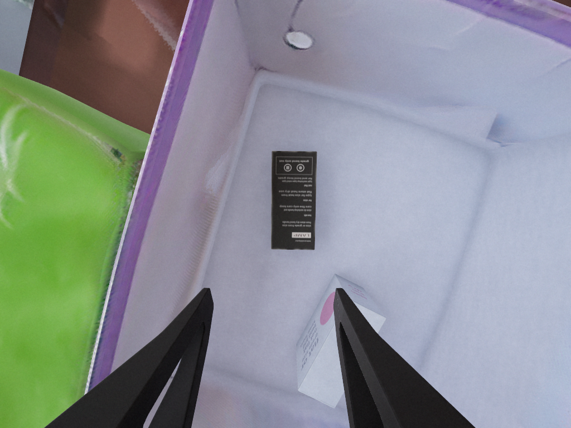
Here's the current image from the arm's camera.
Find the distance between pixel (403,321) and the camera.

26.6 cm

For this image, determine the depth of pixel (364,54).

17.1 cm

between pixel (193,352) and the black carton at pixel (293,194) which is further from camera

the black carton at pixel (293,194)

